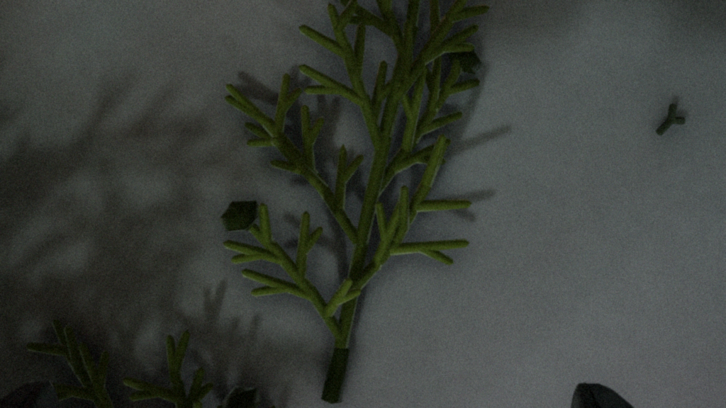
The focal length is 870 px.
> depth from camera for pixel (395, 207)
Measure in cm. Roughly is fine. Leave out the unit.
17
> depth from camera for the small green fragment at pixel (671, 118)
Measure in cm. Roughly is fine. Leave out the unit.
18
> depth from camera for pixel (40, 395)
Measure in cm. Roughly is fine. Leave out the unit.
9
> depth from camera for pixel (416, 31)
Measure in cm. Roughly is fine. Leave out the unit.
17
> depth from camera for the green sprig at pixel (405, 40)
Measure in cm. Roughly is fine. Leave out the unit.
16
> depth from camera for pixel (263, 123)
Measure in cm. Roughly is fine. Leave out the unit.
17
